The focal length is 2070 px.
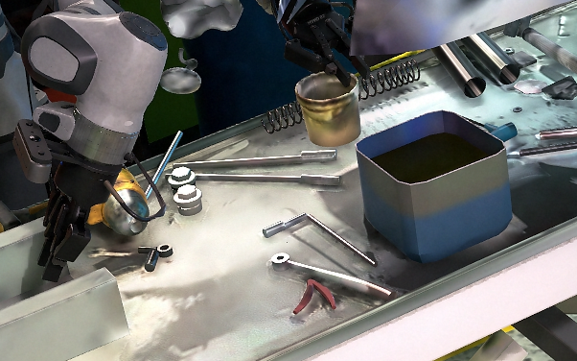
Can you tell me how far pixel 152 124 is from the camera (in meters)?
4.56

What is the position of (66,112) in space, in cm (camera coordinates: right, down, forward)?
(-28.1, -8.6, 262.3)

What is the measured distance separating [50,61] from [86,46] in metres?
0.05

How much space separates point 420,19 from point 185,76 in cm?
35.7

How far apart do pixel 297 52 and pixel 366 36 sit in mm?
357

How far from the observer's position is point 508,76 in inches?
122.02

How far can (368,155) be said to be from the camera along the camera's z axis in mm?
2774

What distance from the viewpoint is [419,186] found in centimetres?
262.9

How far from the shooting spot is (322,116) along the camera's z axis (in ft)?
9.75

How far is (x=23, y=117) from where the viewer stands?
315.5 cm

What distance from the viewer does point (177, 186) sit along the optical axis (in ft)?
9.60

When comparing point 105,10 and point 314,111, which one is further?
point 314,111

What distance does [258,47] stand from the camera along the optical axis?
155.29 inches

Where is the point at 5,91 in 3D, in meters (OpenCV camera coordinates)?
(-0.427, -0.134, 3.127)

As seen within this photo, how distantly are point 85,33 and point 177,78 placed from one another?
9.46 inches

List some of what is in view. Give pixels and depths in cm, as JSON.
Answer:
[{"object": "silver hex-head cap", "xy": [185, 193], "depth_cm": 288.1}, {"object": "long silver rod", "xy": [322, 155], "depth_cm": 295.7}, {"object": "silver metal rod", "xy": [287, 179], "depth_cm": 292.2}]

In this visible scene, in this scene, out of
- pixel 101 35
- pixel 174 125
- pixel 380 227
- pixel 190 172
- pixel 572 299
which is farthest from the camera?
pixel 174 125

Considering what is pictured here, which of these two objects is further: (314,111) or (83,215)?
(314,111)
